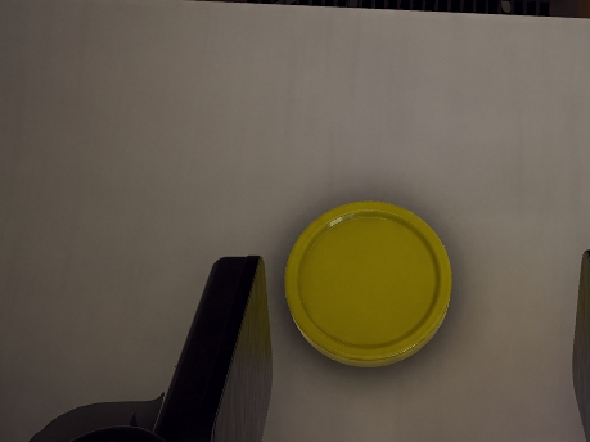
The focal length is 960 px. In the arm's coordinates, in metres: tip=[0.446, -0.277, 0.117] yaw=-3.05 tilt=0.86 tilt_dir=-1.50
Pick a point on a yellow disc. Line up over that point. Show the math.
Yellow disc: pixel (361, 306)
Spot straight below the gripper: (415, 383)
Error right in the image ~ -0.011 m
Error up in the image ~ 0.013 m
Image right, in the arm's axes = (cos(yaw), sin(yaw)) = (cos(-3.05), sin(-3.05)) = (-0.996, -0.091)
Image up, in the arm's axes = (-sin(yaw), cos(yaw)) = (0.091, -0.996)
Move = error right * image right + error up * image up = -0.011 * (-0.996, -0.091) + 0.013 * (0.091, -0.996) = (0.012, -0.012) m
Goal = tip + move = (0.446, -0.277) + (0.012, -0.012) = (0.458, -0.289) m
Distance to move = sqrt(0.012**2 + (-0.012)**2) = 0.017 m
Already lined up (within 0.02 m)? 0.017 < 0.02, so yes
